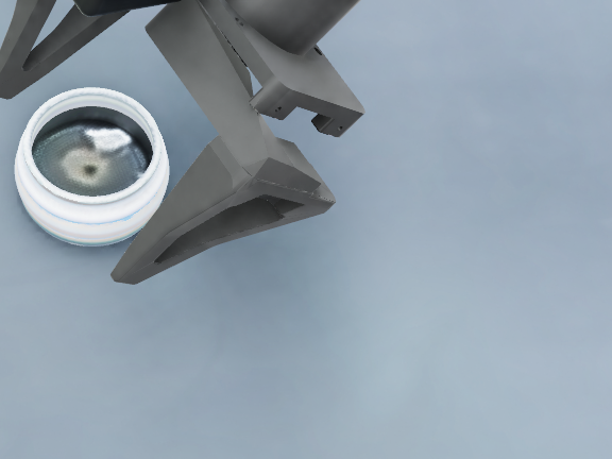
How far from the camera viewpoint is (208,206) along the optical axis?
768mm

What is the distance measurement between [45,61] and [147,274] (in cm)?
9.5

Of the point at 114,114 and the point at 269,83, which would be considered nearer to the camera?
the point at 269,83

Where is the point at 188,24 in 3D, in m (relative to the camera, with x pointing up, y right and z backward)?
(0.070, -0.040, -0.773)

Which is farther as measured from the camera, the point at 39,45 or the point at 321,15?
the point at 39,45

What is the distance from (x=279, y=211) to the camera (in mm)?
801

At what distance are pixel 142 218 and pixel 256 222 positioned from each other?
144 millimetres

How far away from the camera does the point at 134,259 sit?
0.798 metres

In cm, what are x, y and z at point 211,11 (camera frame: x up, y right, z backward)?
(7.4, -3.2, -77.0)

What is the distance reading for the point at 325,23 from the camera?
787 millimetres

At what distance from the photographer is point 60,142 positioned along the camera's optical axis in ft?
3.116

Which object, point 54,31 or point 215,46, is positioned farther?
point 54,31

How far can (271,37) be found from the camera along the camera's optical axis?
30.71 inches

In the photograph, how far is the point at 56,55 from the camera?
85.0cm

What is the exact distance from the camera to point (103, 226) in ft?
3.070

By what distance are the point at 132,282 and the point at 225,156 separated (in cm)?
7.8

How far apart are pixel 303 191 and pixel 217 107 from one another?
46 millimetres

